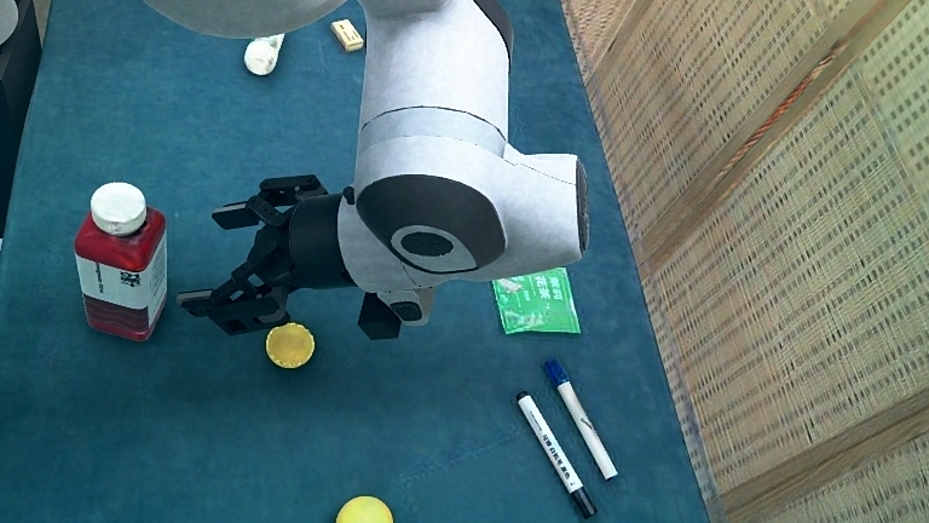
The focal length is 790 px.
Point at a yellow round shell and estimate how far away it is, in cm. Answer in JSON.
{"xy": [280, 345], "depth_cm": 80.0}
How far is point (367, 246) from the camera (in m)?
0.57
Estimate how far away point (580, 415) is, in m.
0.85
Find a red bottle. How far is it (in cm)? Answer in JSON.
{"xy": [134, 311], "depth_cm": 70.8}
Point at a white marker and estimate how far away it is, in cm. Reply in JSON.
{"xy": [583, 423], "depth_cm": 84.4}
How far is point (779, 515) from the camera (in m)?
1.14
